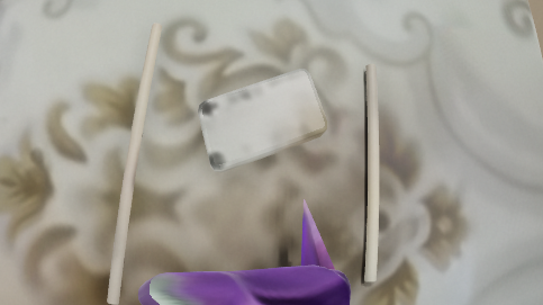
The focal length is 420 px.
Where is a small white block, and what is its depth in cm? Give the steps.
Pixel: (299, 117)
Edges: (204, 139), (319, 98)
Span in pixels = sqrt((319 - 204)^2 + (139 - 98)^2) = 122 px
Actual span: about 4.1 cm
Depth = focal length * actual span / span in pixels = 420 * 4.1 / 122 = 14.1 cm
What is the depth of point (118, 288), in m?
0.125
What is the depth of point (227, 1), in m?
0.164
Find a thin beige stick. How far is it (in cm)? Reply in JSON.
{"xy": [126, 203], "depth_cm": 13.4}
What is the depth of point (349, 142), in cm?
14.5
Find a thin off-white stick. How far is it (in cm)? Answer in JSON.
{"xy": [373, 95], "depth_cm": 14.6}
